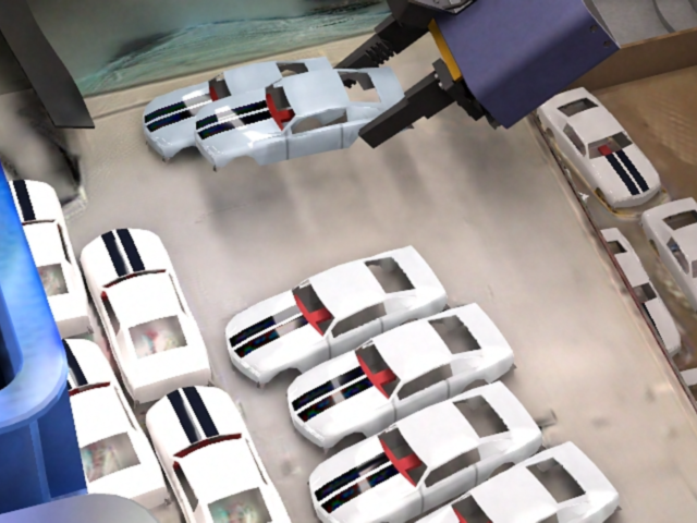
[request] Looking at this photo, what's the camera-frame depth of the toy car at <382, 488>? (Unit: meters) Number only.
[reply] 1.09
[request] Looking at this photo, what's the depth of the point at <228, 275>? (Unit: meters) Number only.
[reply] 1.23
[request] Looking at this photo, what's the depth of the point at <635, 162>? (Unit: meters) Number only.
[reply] 1.64
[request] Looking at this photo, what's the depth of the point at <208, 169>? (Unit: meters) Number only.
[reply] 1.29
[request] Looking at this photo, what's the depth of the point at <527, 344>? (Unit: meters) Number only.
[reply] 1.18
